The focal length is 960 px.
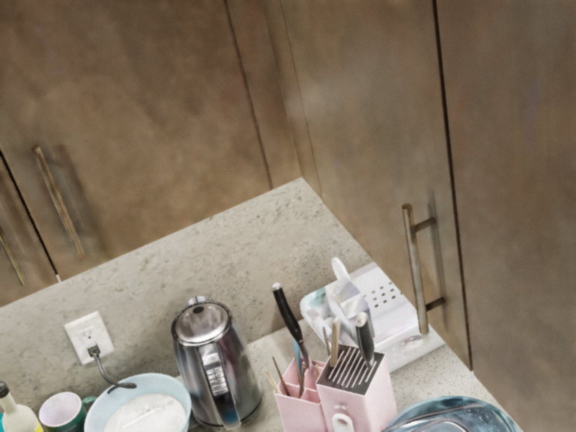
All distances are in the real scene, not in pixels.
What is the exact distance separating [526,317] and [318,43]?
45.5 cm

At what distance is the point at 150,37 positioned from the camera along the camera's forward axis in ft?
4.374

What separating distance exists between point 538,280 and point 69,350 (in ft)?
4.091

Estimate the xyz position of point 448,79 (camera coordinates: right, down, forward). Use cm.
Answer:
(15.3, -13.1, 91.6)

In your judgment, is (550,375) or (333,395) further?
(333,395)

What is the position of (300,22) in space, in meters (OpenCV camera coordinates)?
(0.016, -0.253, 1.254)

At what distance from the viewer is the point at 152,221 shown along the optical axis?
1.497 meters

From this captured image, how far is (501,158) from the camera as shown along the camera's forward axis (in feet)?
2.891

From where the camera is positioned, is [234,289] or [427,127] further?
[234,289]

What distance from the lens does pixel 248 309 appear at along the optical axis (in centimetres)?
207.9

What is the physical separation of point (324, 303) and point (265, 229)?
208 mm

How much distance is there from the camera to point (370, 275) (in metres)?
2.059

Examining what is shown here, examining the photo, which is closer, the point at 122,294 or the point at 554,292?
the point at 554,292

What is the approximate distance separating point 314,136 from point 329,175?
0.062m

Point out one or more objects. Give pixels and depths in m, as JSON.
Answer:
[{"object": "light blue bowl", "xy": [161, 382], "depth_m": 1.981}]

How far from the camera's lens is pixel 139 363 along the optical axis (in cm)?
203.1

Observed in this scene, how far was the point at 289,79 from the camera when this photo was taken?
1410 millimetres

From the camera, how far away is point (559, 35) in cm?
71.1
